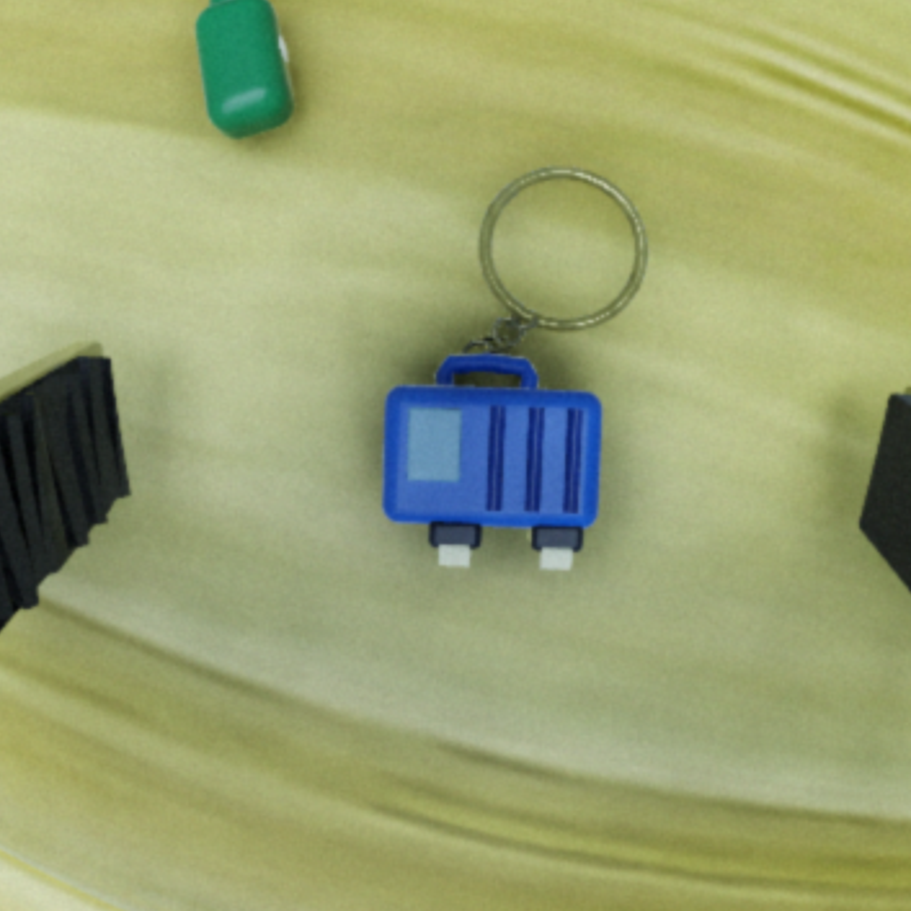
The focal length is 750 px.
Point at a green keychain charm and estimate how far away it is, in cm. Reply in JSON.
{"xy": [256, 94], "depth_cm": 9.7}
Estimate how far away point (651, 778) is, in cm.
10.4
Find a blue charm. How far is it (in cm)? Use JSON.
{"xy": [427, 458], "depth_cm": 9.6}
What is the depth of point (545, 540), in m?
0.097
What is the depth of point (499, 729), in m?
0.104
